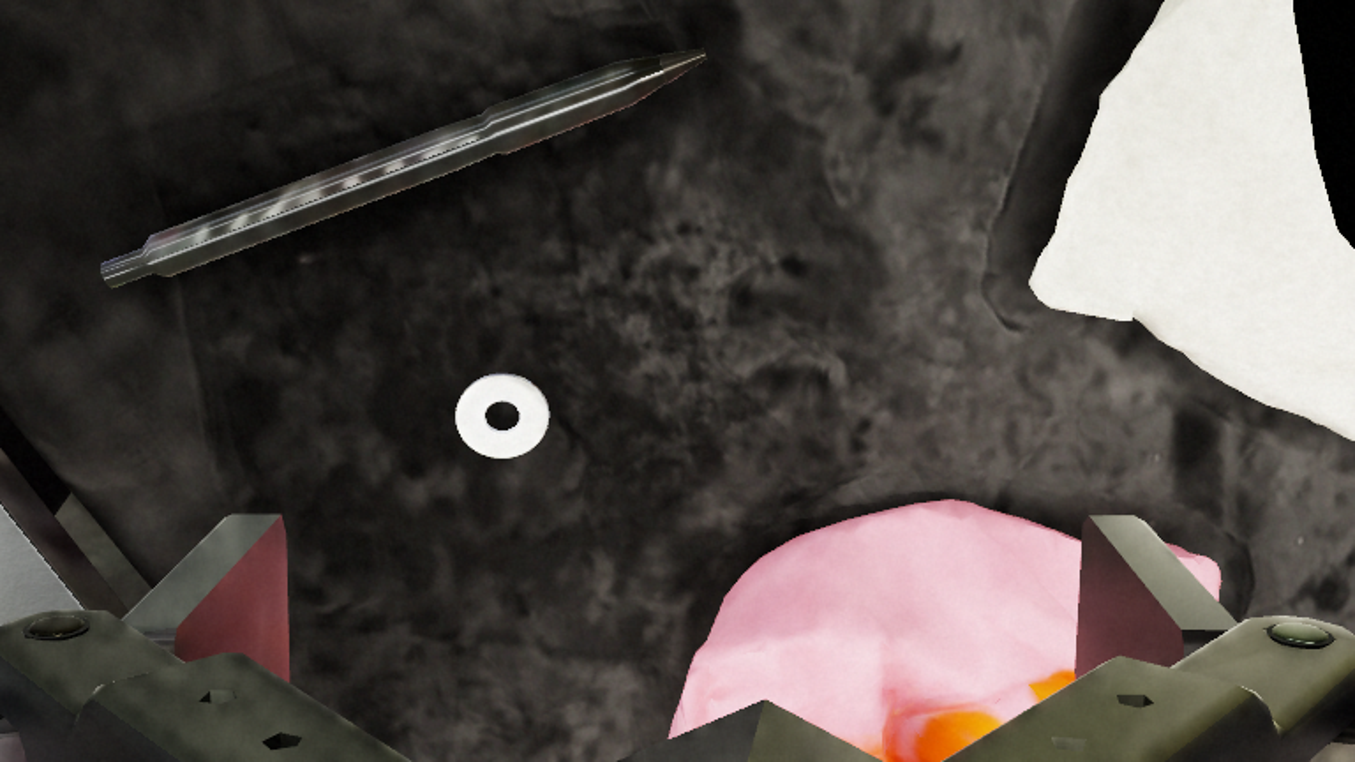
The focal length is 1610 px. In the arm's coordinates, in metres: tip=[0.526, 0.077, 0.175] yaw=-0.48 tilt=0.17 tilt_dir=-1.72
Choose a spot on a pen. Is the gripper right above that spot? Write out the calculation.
Pen: pixel (274, 209)
Where the gripper would land: (632, 177)
Offset right in the image ≈ -0.080 m
Offset up in the image ≈ -0.003 m
Image right, in the arm's axes = (cos(yaw), sin(yaw)) = (cos(-0.48), sin(-0.48)) = (0.887, -0.462)
Image up, in the arm's axes = (-sin(yaw), cos(yaw)) = (0.462, 0.887)
Move = offset right × image right + offset up × image up = -0.080 × (0.887, -0.462) + (-0.003) × (0.462, 0.887) = (-0.072, 0.034) m
Target = tip + move = (0.526, 0.077) + (-0.072, 0.034) = (0.454, 0.111) m
Length of the move = √((-0.072)² + 0.034²) = 0.080 m
Lined up (within 0.02 m)? 0.080 ≥ 0.02, so no
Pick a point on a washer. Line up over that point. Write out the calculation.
Washer: pixel (523, 394)
Where the gripper would land: (632, 177)
Offset right in the image ≈ -0.026 m
Offset up in the image ≈ -0.052 m
Image right, in the arm's axes = (cos(yaw), sin(yaw)) = (cos(-0.48), sin(-0.48)) = (0.887, -0.462)
Image up, in the arm's axes = (-sin(yaw), cos(yaw)) = (0.462, 0.887)
Move = offset right × image right + offset up × image up = -0.026 × (0.887, -0.462) + (-0.052) × (0.462, 0.887) = (-0.047, -0.034) m
Target = tip + move = (0.526, 0.077) + (-0.047, -0.034) = (0.479, 0.043) m
Length of the move = √((-0.047)² + (-0.034)²) = 0.058 m
Already lined up (within 0.02 m)? 0.058 ≥ 0.02, so no
